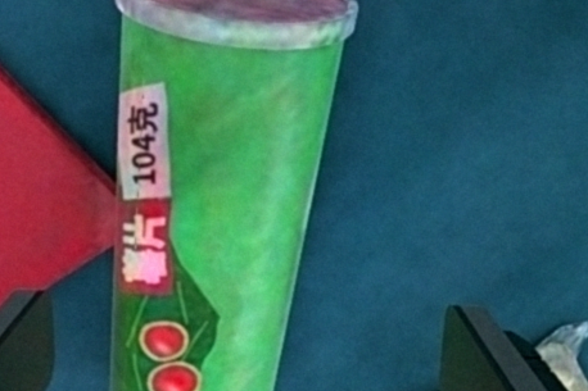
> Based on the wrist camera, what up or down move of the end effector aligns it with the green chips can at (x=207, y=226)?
up 7 millimetres
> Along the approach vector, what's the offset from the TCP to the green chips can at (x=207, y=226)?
47 millimetres
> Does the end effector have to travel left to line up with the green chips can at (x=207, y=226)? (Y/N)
Y
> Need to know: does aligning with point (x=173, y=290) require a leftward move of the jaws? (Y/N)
Y
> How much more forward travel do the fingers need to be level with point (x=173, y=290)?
55 millimetres
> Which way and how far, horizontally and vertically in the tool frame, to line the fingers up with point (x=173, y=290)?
left 25 millimetres, down 17 millimetres
